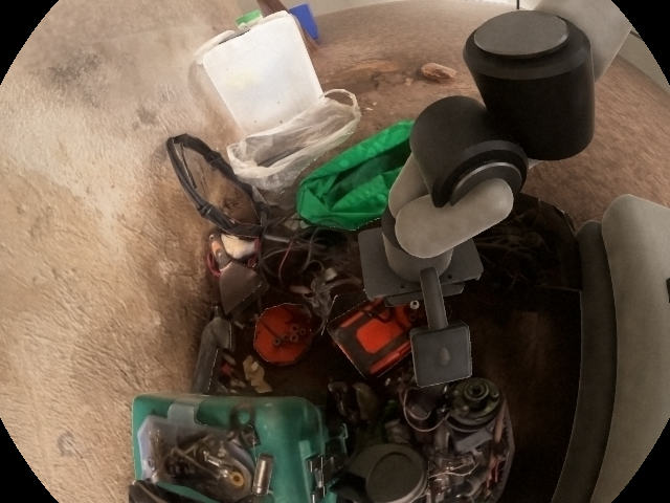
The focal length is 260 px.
Can you tell how far the translucent plastic bag located at (260, 151) is from the camera?
Answer: about 17.6 inches
is the spot at pixel (380, 167) closer than 9 inches to the camera
Answer: no
Compare the depth of the translucent parts tray located at (183, 461) and the spot at pixel (433, 490). Which is farther?
Answer: the spot at pixel (433, 490)
From this vantage point, how far off is the spot at pixel (362, 346)?
Answer: about 12.5 inches
